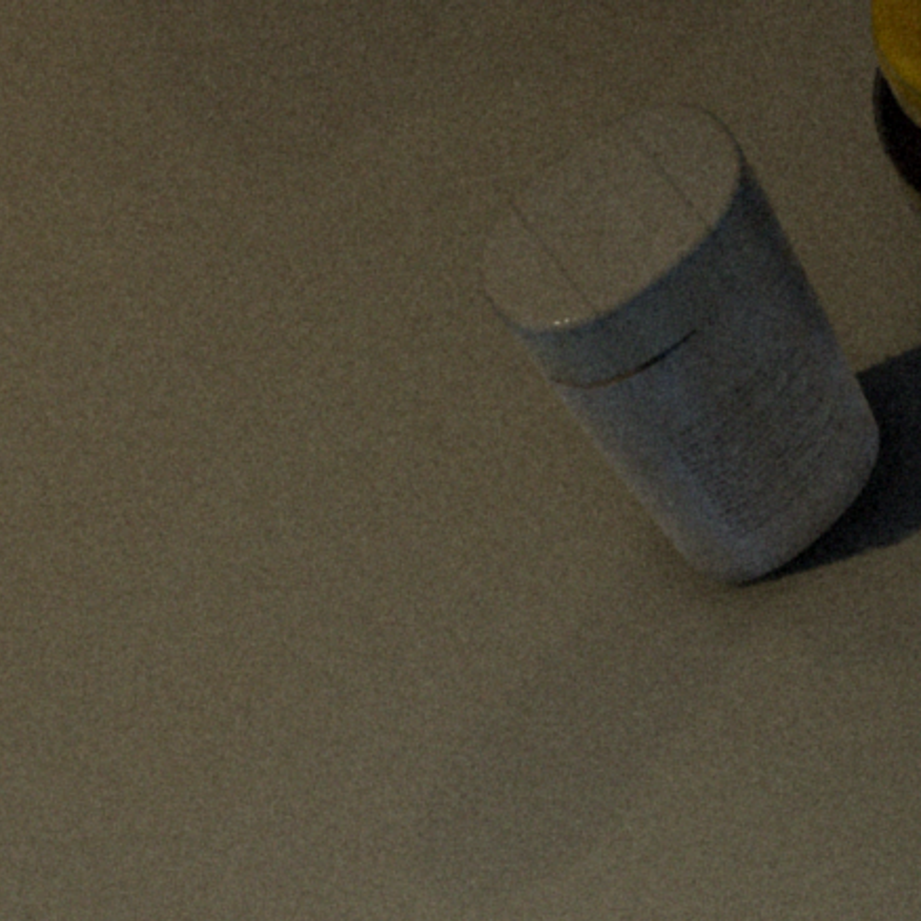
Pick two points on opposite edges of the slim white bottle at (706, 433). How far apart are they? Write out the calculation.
Physical size ≈ 4.5 cm
Edge pixels: (626, 487), (840, 346)
Apparent size = sqrt((840 - 626)^2 + (487 - 346)^2) = 256 px
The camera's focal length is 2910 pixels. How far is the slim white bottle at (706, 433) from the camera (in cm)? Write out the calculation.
Depth = focal length * physical size / apparent size = 2910 * 4.5 / 256 = 51.2 cm
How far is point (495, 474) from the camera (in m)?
0.573
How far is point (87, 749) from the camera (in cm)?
58.2
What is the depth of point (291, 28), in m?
0.620
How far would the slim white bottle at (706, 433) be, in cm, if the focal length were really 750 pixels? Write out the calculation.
Depth = focal length * physical size / apparent size = 750 * 4.5 / 256 = 13.2 cm
